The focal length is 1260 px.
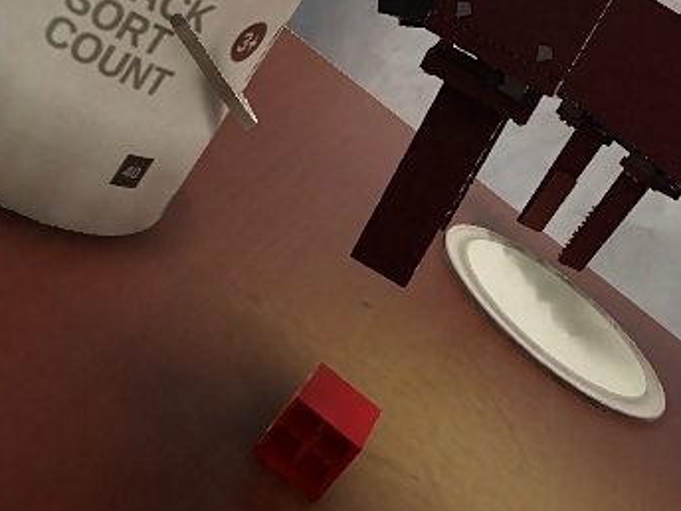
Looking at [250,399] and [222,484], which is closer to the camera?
[222,484]

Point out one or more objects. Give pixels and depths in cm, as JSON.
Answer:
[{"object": "white storage bucket", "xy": [78, 98], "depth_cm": 49.2}, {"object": "white round disc", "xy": [581, 355], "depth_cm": 79.9}, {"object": "red toy brick", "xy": [307, 420], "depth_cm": 49.8}]

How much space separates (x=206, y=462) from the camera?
0.463 meters

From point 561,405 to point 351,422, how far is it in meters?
0.274

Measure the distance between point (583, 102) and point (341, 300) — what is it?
277 mm

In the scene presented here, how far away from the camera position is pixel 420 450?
577 millimetres

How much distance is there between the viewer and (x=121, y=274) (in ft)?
1.743

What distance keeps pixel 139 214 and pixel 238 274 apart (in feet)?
0.220

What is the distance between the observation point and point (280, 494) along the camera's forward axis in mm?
477

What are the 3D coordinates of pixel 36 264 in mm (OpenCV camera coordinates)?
(-121, 4, 495)

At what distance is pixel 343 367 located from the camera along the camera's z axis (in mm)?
593

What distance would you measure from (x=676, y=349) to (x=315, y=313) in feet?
1.438

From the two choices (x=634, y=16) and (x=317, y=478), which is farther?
(x=634, y=16)

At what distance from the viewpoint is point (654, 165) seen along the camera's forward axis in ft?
2.589

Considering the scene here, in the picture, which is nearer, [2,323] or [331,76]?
[2,323]

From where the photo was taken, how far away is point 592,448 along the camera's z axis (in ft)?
2.321

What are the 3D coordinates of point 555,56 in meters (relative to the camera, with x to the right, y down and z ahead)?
(0.061, -0.057, 0.363)

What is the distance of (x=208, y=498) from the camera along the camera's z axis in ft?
1.464
